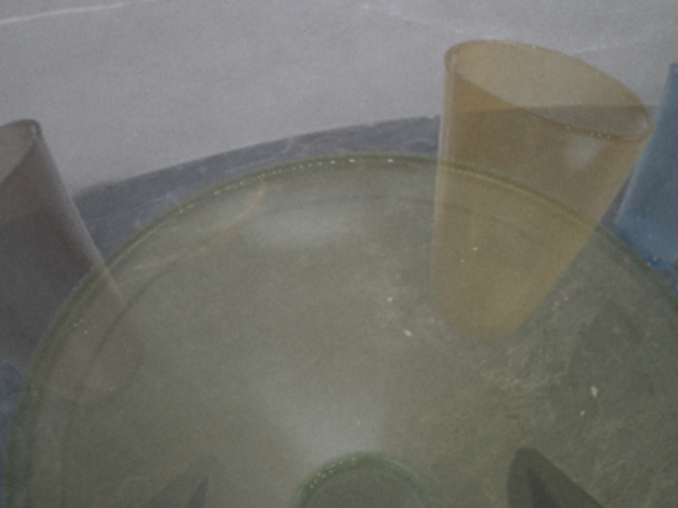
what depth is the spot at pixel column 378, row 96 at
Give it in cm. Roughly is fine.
36 centimetres

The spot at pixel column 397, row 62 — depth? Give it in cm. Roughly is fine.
34 centimetres

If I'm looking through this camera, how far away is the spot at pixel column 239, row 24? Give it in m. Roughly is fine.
0.28 metres

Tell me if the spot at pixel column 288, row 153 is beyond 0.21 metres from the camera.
yes

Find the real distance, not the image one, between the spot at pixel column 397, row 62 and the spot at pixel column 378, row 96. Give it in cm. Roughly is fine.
4 centimetres

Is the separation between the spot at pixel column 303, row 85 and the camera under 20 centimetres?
no

